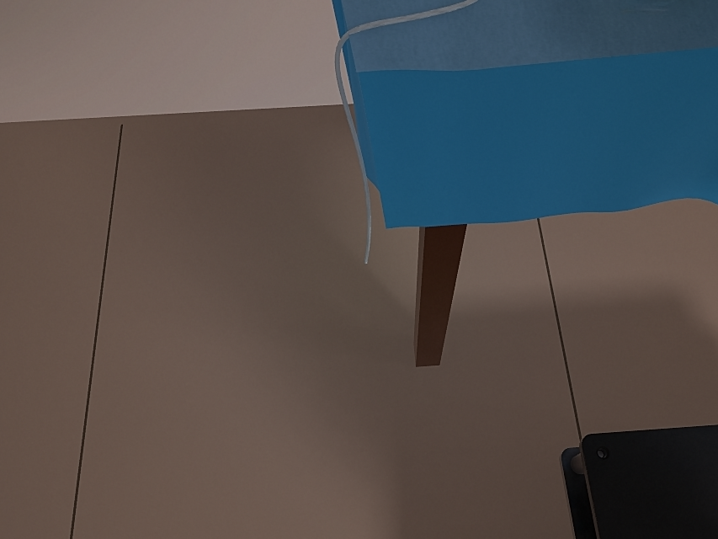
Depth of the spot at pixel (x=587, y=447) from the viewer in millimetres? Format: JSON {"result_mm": 618}
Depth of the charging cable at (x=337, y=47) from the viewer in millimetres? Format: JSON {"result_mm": 369}
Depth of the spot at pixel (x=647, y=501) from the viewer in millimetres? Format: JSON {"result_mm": 594}
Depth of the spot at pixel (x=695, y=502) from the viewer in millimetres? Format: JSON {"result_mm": 591}
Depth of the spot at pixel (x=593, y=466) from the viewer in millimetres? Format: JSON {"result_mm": 610}
